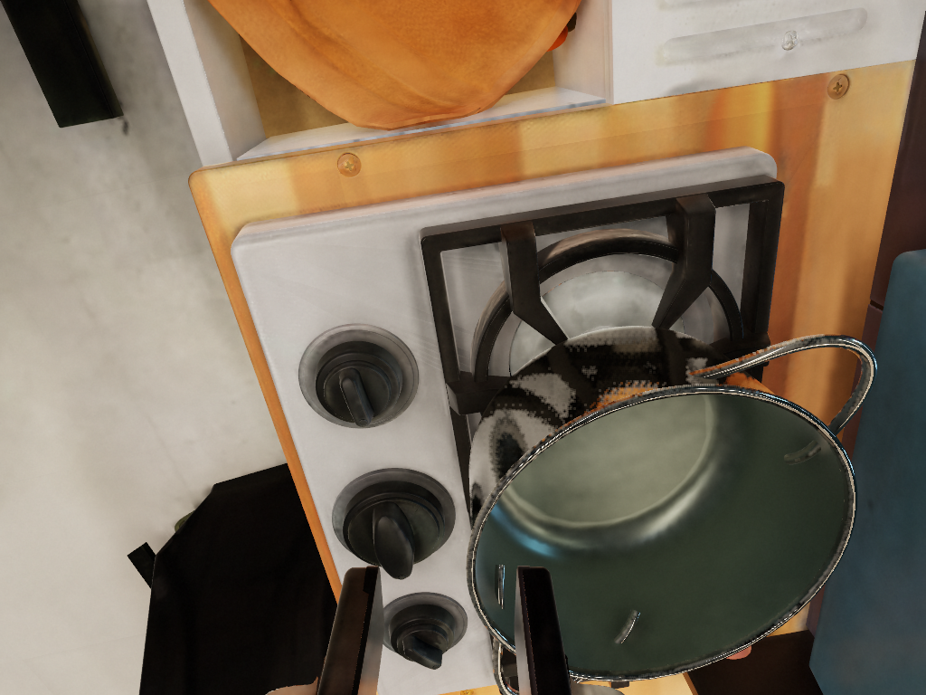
How far from the tips of my gripper is the steel pot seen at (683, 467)?
A: 3.1 inches
B: 6.3 inches
B: 6.3 inches
Exercise: find the lateral displacement from the fingertips to the stove knob seen at (413, 534).
A: 0.8 inches to the left
B: 0.8 inches to the right
A: 0.8 inches to the left
The point at (409, 524) sideways from the fingers: how far?
A: 0.9 inches to the left
B: 0.9 inches to the right
A: 0.9 inches to the left
Robot hand: nearer to the point at (820, 686) or to the point at (811, 687)?
A: the point at (811, 687)
B: the point at (820, 686)
B: the point at (820, 686)
